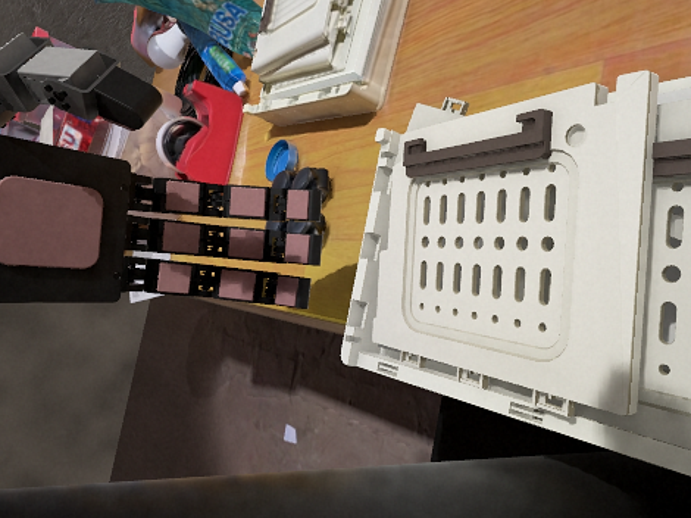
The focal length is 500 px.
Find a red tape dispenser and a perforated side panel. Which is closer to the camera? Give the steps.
Red tape dispenser: pixel (216, 114), depth ≈ 79.4 cm
Perforated side panel: pixel (591, 352), depth ≈ 27.6 cm
Depths: 27.6 < 79.4
Closer to the camera: perforated side panel
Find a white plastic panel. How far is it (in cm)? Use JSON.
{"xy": [360, 30], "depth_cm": 52.0}
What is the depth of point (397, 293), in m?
0.417
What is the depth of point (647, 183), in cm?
26.1
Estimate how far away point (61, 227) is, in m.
0.344
